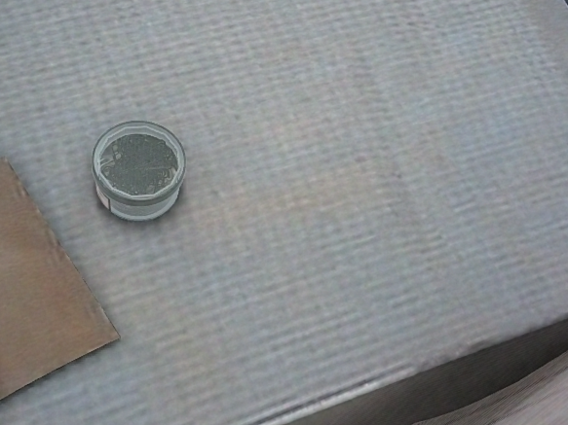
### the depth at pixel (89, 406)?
About 48.2 centimeters.

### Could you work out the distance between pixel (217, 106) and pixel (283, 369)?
About 19.8 centimeters.

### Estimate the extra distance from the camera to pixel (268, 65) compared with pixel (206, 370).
About 11.2 centimeters.

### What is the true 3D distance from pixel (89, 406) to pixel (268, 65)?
About 28.3 centimeters.

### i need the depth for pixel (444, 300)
About 55.5 centimeters.

